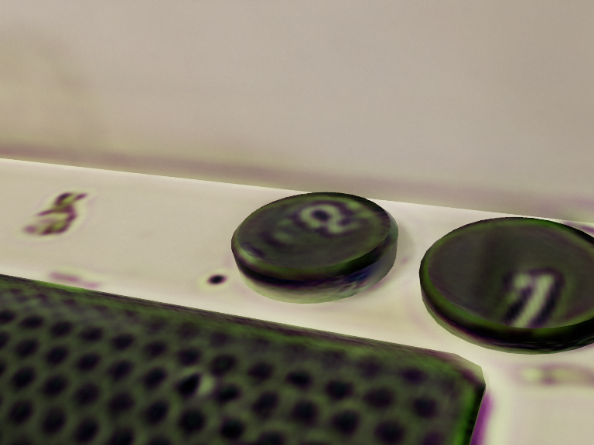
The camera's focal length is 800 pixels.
<question>Does the gap between the lens and pixel (365,315) exceed 5.8 centimeters? (Y/N)</question>
<answer>Y</answer>
<question>Which object has the greater depth, pixel (262,188) or pixel (310,401)?</question>
<answer>pixel (262,188)</answer>
<question>How far from the camera would you say pixel (108,361) is?</question>
<answer>roughly 13.9 centimeters</answer>
<question>I'm wondering how far pixel (365,315) is from pixel (108,361).</question>
<answer>roughly 4.6 centimeters</answer>
<question>What is the depth value of pixel (111,319)?</question>
<answer>roughly 14.8 centimeters</answer>
